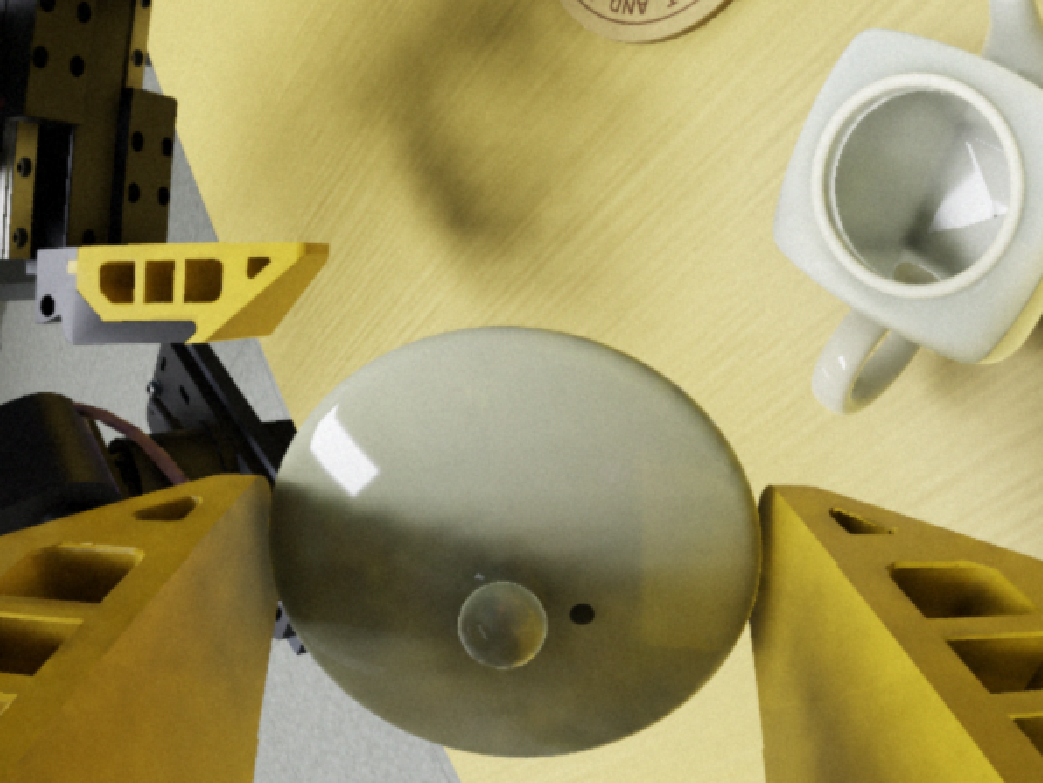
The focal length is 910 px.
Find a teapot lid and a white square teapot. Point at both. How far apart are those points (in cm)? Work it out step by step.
Teapot lid: at (555, 626), depth: about 9.2 cm
White square teapot: at (959, 247), depth: about 21.9 cm
Difference across the image: about 13.4 cm
Depth difference = 21.9 - 9.2 = 12.7 cm
Total distance = sqrt(difference across the image^2 + depth difference^2) = sqrt(13.4^2 + 12.7^2) = 18.5 cm
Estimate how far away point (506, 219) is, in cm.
33.9
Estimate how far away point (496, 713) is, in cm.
9.8
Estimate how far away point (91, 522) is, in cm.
7.8
